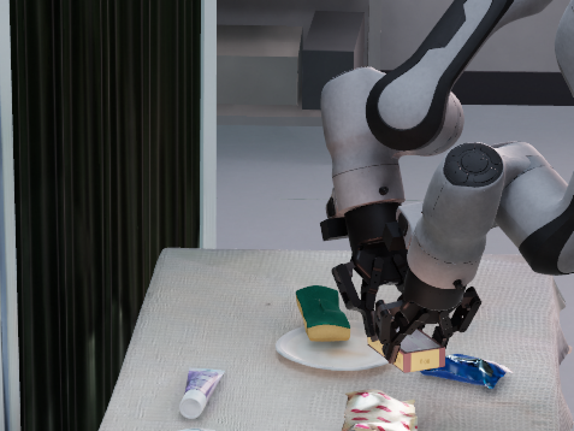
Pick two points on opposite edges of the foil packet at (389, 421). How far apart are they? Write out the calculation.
Actual size ~ 9.6 cm
Edge pixels: (344, 413), (417, 427)
Size in pixels = sqrt((417 - 344)**2 + (427 - 413)**2) = 74 px
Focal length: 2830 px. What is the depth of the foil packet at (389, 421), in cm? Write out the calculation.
Distance = focal length * actual size / size in pixels = 2830 * 9.6 / 74 = 367.1 cm
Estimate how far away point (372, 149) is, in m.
3.62
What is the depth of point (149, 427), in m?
3.67
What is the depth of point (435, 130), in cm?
352.2
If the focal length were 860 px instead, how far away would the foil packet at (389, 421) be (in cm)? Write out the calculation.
Distance = focal length * actual size / size in pixels = 860 * 9.6 / 74 = 111.6 cm
